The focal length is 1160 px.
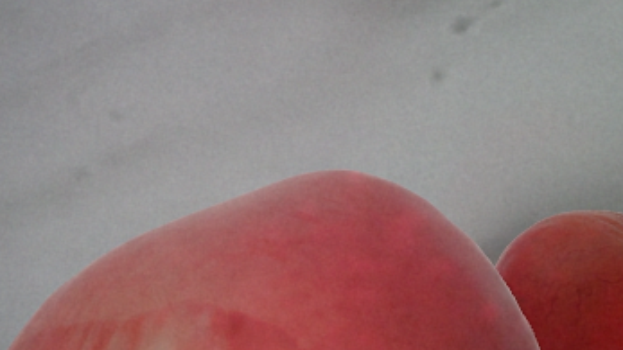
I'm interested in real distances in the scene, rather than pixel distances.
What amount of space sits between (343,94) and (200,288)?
0.138m

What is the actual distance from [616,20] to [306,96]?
0.066m

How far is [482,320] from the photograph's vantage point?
0.115m

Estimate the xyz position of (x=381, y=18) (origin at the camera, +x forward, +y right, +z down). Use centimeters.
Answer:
(23.7, 1.4, -3.2)

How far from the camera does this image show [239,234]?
114mm

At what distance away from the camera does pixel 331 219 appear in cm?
11.7

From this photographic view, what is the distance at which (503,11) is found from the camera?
23.6 cm

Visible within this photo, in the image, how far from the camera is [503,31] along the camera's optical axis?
0.238 m

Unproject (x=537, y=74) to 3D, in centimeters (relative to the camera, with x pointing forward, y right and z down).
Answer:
(24.1, 4.7, -2.1)

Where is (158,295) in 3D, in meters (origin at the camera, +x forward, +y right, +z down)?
(0.111, -0.014, 0.011)

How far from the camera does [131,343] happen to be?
109 millimetres

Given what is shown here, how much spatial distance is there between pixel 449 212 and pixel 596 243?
0.044 metres

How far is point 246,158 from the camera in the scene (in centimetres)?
25.0

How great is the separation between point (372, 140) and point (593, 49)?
50 mm

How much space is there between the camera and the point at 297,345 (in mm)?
104

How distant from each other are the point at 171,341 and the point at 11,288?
6.50 inches

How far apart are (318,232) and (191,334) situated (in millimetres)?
17

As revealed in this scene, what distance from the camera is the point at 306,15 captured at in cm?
23.7
